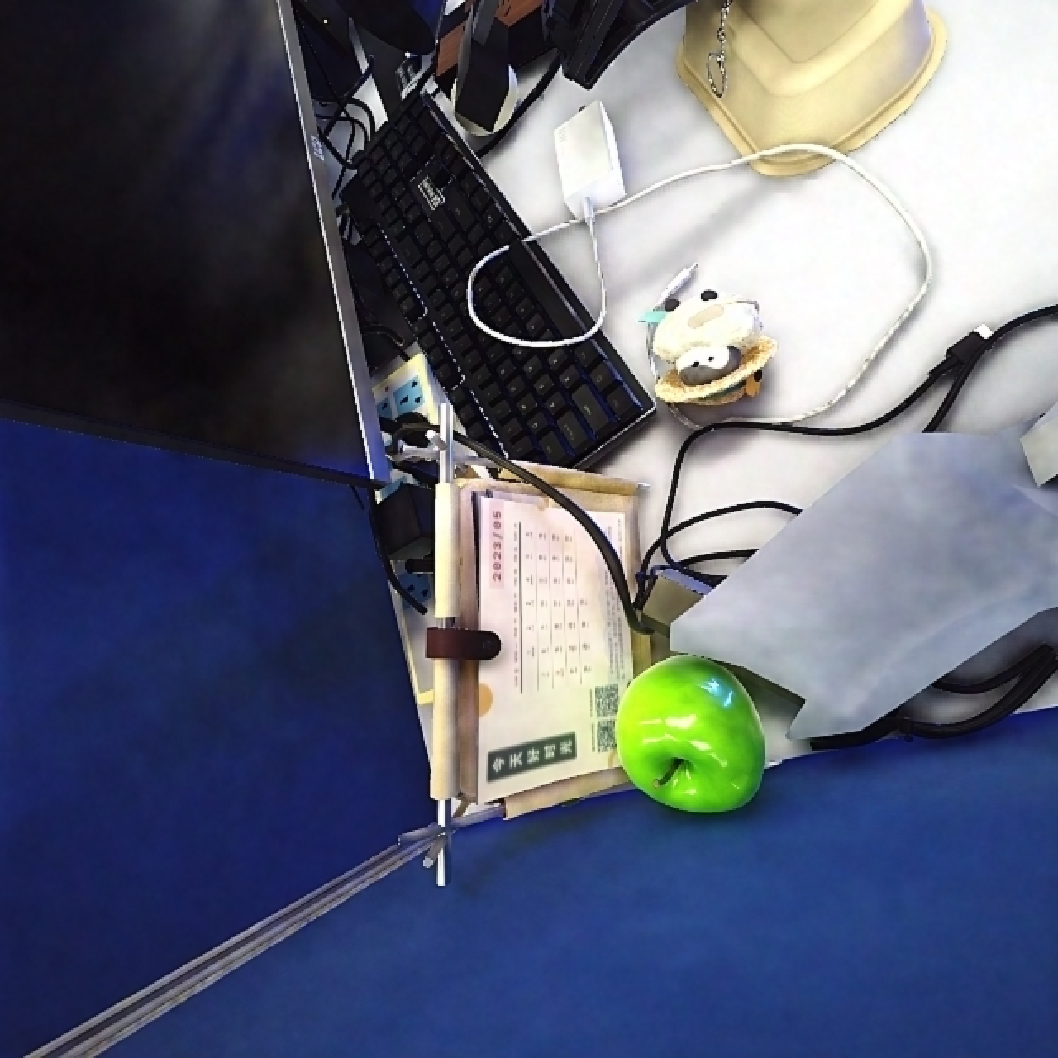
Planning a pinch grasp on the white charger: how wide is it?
4.7 cm
